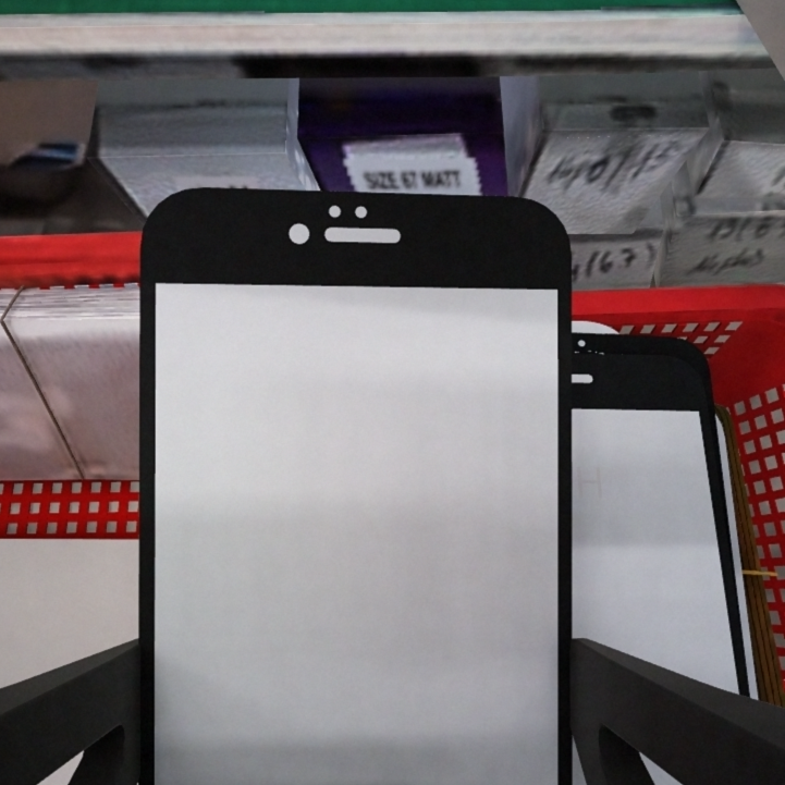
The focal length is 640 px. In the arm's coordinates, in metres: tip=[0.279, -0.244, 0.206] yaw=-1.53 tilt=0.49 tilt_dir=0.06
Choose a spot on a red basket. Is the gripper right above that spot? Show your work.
Red basket: at (89, 256)
Going straight down, the gripper lands at: (368, 628)
Error right in the image ≈ -0.087 m
Error up in the image ≈ 0.113 m
Image right, in the arm's axes = (cos(yaw), sin(yaw)) = (cos(-1.53), sin(-1.53)) = (0.041, -0.999)
Image up, in the arm's axes = (-sin(yaw), cos(yaw)) = (0.999, 0.041)
Move = error right * image right + error up * image up = -0.087 * (0.041, -0.999) + 0.113 * (0.999, 0.041) = (0.109, 0.092) m
Target = tip + move = (0.279, -0.244) + (0.109, 0.092) = (0.388, -0.152) m
Length of the move = sqrt(0.109^2 + 0.092^2) = 0.143 m
Lined up (within 0.02 m)? 0.143 >= 0.02, so no
